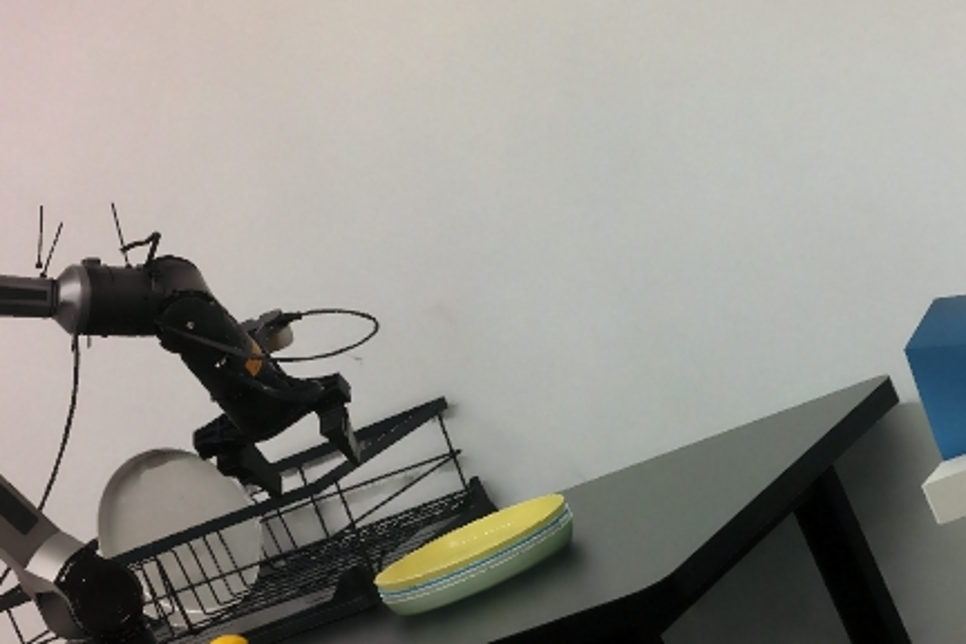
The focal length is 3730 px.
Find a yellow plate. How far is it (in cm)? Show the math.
Location: (399, 573)
Endpoints: (380, 589), (563, 497)
Span in pixels = sqrt((563 - 380)^2 + (589 - 497)^2) = 205 px
Physical span: about 18.9 cm
Distance = focal length * physical span / span in pixels = 3730 * 18.9 / 205 = 343.9 cm
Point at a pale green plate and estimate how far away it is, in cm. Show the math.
Location: (564, 537)
Endpoints: (396, 614), (572, 532)
Span in pixels = sqrt((572 - 396)^2 + (614 - 532)^2) = 194 px
Physical span: about 17.0 cm
Distance = focal length * physical span / span in pixels = 3730 * 17.0 / 194 = 326.9 cm
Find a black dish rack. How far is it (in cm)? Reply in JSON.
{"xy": [421, 417], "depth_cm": 361.4}
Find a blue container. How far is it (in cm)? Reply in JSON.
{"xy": [964, 387], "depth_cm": 288.0}
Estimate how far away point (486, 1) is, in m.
3.525
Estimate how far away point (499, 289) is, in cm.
361.5
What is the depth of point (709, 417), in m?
3.575
